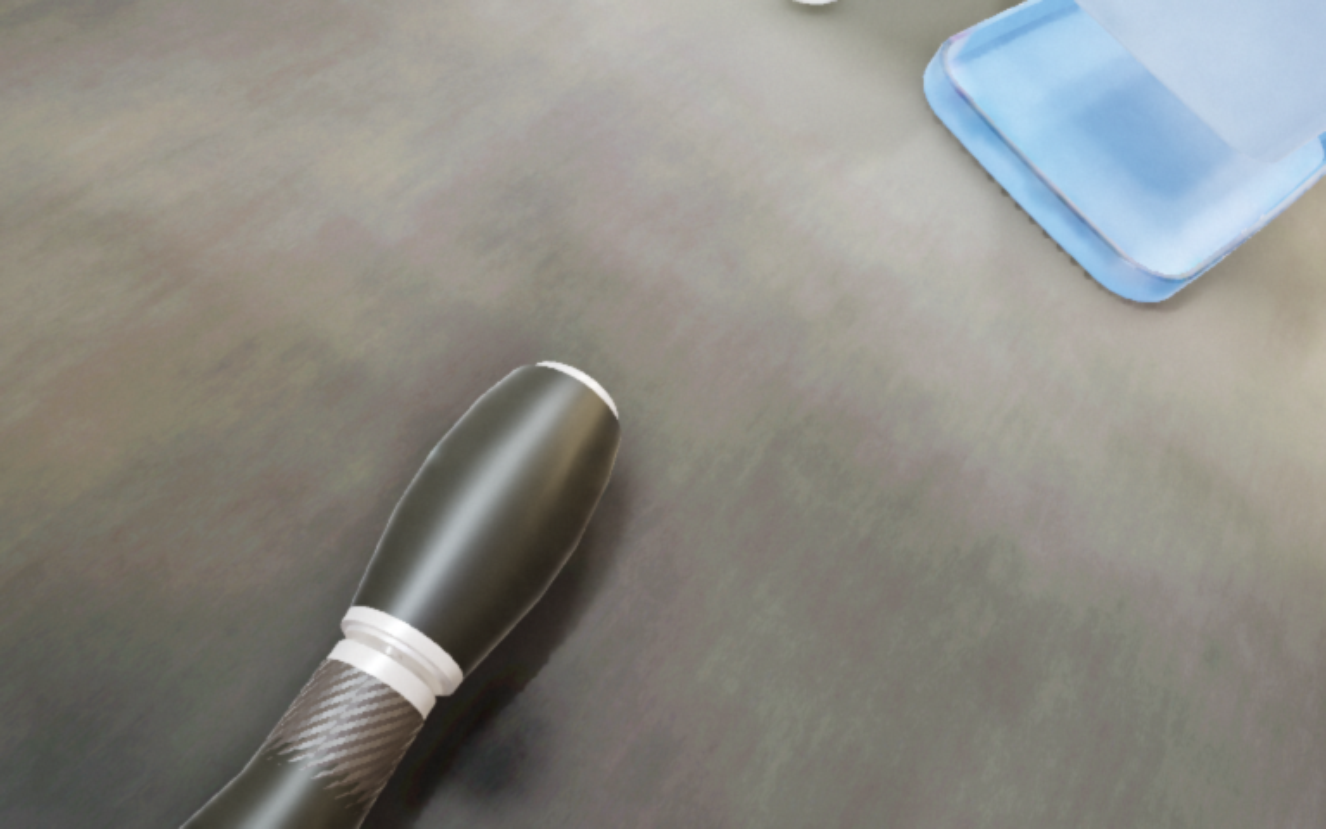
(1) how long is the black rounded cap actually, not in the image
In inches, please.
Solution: 1.8 inches
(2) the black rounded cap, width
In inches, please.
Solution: 0.9 inches
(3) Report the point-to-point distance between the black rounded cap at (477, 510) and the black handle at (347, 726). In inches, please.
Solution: 1.1 inches
